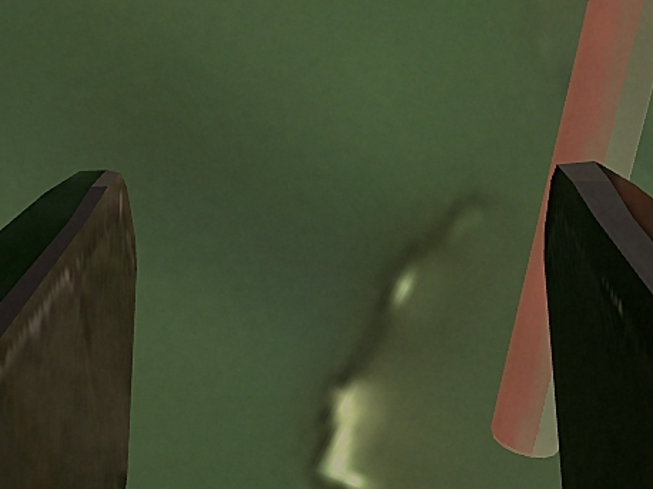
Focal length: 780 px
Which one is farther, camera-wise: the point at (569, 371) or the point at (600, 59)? the point at (600, 59)
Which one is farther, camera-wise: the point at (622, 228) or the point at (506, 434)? the point at (506, 434)
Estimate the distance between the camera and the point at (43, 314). ~59 millimetres
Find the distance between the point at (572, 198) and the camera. ~75 millimetres
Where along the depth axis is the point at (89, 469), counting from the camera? ~69 millimetres
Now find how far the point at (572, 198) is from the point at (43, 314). ~49 millimetres
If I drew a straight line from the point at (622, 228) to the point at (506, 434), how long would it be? ~95 millimetres
